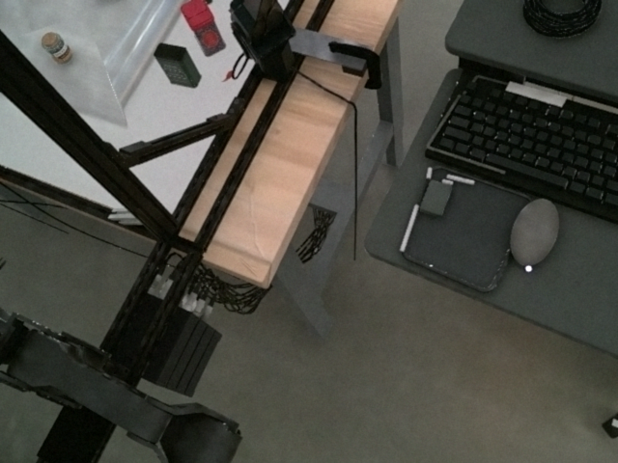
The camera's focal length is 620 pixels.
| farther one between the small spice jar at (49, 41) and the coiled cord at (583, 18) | The small spice jar |
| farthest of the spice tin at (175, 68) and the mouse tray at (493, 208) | The spice tin |
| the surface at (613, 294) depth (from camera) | 82 cm |
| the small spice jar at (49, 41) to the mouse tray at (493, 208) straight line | 87 cm |
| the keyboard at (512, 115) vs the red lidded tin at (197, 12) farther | The red lidded tin |
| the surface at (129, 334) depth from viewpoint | 99 cm |
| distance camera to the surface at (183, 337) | 99 cm |
